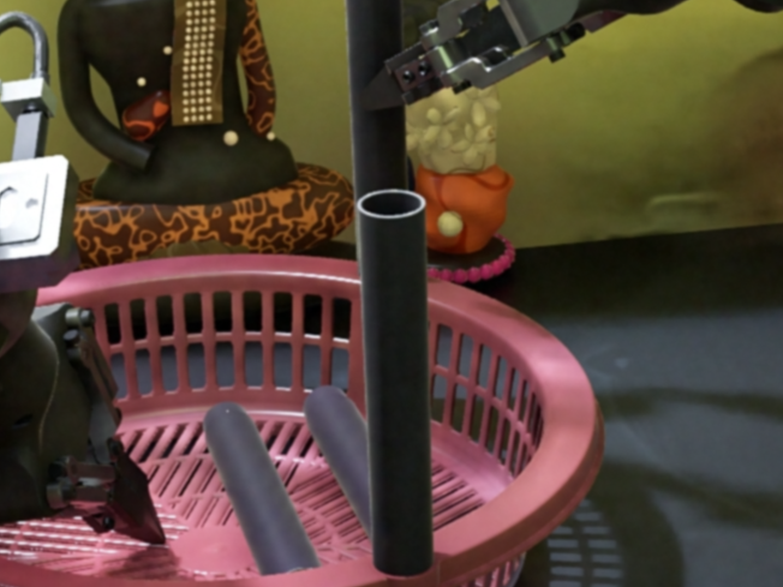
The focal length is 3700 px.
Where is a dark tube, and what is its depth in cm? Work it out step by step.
Position in the image: (406, 329)
Endpoints: (390, 190), (407, 575)
Size in pixels = sqrt((407 - 390)**2 + (575 - 190)**2) = 385 px
Physical size ~ 14.4 cm
Depth = focal length * physical size / size in pixels = 3700 * 14.4 / 385 = 138.4 cm
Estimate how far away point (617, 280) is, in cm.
173.6
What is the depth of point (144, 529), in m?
1.488
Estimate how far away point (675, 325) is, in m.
1.688
